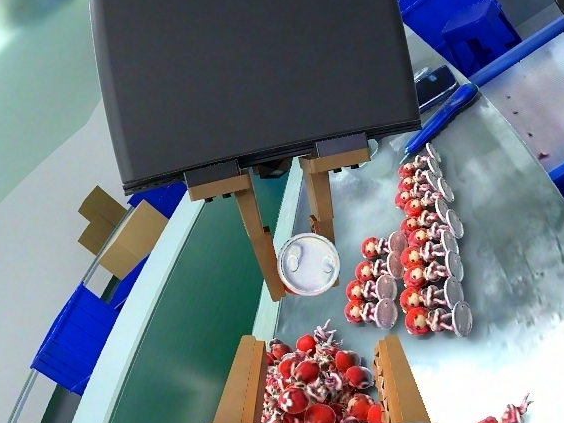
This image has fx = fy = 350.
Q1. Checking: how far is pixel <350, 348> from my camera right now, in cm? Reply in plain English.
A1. Along the camera's viewing axis, pixel <350, 348> is 28.2cm out.

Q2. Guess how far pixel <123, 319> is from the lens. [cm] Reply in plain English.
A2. In camera coordinates, pixel <123, 319> has a depth of 97.1cm.

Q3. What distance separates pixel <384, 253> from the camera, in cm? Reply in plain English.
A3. Pixel <384, 253> sits 31.5cm from the camera.

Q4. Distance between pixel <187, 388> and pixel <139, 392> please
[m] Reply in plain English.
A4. Taking depth into account, pixel <187, 388> and pixel <139, 392> are 0.189m apart.

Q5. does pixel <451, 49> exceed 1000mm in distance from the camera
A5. yes

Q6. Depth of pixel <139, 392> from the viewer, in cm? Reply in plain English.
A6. Looking through the camera, pixel <139, 392> is about 54.9cm away.

